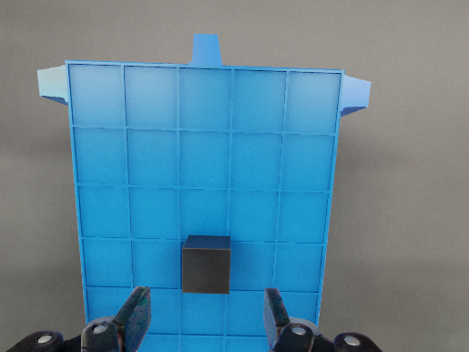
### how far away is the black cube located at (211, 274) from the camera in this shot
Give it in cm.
It's 20.2 cm away.

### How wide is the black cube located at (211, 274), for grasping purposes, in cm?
Best guess: 3.4 cm.

